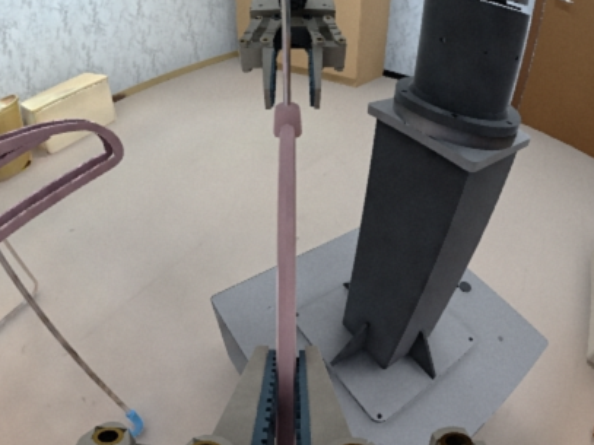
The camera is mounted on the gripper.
Query: depth of point (216, 203)
Result: Approx. 135.1 cm
Query: Point (402, 403) further away than point (250, 231)? Yes or no?
Result: No
Query: How much distance separates the camera from point (215, 234)?
Result: Approx. 121.6 cm
Query: What's the distance from my viewpoint to point (19, 242)?
Result: Approx. 117.3 cm
Query: depth from camera for point (13, 347)
Result: Approx. 80.5 cm
Query: What distance separates point (321, 415) from the camera?
Result: Approx. 6.7 cm
